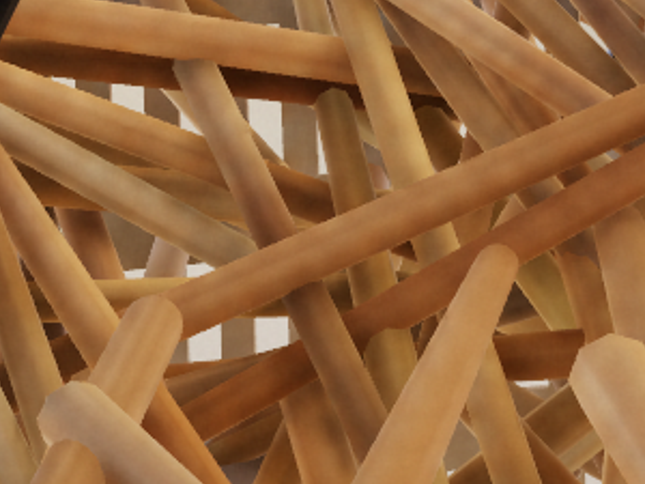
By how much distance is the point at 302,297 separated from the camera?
33.2 centimetres

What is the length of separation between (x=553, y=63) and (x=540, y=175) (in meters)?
0.035

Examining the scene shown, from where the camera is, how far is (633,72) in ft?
1.260

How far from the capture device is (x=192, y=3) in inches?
17.46

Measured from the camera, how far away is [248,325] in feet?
1.505

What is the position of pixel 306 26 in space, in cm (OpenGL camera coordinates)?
(-0.3, 3.5, -42.5)

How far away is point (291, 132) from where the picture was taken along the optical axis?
45.7cm

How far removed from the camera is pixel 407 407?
0.246 metres

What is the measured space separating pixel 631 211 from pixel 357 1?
0.078 m

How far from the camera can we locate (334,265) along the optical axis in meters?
0.333

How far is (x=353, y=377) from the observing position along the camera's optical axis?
314 mm

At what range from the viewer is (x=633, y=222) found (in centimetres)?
32.9

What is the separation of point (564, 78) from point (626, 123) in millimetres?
28

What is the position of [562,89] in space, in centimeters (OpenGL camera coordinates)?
(3.3, 2.1, -36.2)

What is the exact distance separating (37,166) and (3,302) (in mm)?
52

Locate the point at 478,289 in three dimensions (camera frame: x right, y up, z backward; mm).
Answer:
(18, -5, -303)

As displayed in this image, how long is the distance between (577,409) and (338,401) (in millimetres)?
42
